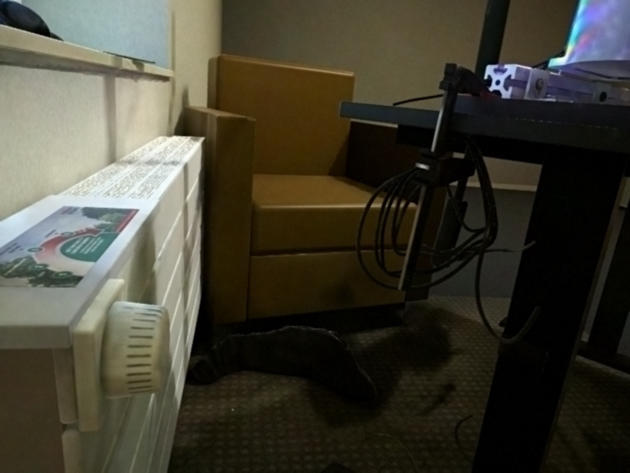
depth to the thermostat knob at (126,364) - 28 cm
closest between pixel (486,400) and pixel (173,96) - Pixel (486,400)
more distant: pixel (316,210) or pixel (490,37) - Pixel (316,210)
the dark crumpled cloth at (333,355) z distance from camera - 122 cm
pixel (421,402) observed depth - 120 cm
